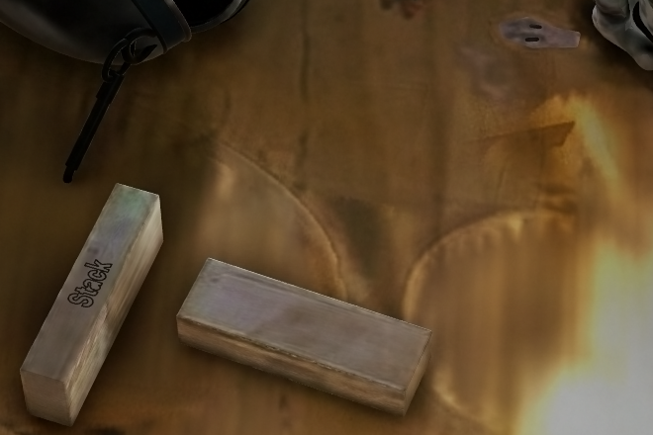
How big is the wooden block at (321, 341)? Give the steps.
Real size: about 7.7 cm
Edges: (187, 297), (422, 375)
Size in pixels = sqrt((422 - 187)^2 + (375 - 297)^2) = 248 px
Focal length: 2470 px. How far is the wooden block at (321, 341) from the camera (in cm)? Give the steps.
Distance from the camera = focal length * real size / size in pixels = 2470 * 7.7 / 248 = 76.7 cm
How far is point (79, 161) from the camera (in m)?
0.801
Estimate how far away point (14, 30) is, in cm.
83.5
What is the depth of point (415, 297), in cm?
78.0
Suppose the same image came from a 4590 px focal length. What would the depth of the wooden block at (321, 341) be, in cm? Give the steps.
Distance from the camera = focal length * real size / size in pixels = 4590 * 7.7 / 248 = 142.5 cm
